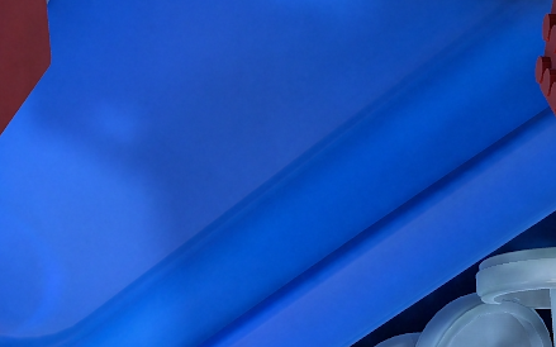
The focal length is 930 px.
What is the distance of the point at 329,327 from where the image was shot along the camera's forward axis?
0.17 metres

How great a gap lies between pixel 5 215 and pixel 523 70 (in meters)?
0.11

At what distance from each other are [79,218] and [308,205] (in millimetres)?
49

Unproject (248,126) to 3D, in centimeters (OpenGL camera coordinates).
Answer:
(-0.6, 0.9, -18.3)

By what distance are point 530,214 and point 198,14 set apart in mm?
72

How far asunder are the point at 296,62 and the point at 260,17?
1.1 centimetres

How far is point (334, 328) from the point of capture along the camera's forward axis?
168 millimetres

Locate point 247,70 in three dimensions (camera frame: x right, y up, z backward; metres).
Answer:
(-0.006, 0.020, -0.180)

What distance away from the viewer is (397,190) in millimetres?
167

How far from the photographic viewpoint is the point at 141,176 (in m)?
0.19

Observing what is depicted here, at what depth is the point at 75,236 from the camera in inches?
7.64

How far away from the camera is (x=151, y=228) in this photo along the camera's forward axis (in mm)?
192

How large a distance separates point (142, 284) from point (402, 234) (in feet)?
0.20

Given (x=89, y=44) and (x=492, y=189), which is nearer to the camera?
(x=492, y=189)

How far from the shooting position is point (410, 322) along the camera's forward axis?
199mm

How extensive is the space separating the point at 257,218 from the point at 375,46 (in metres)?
0.04

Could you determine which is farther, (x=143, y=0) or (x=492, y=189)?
(x=143, y=0)

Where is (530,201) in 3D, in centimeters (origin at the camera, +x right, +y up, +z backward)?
(4.3, -0.5, -15.7)

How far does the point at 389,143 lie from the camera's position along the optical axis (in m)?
0.17

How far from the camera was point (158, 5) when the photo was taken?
0.581 ft
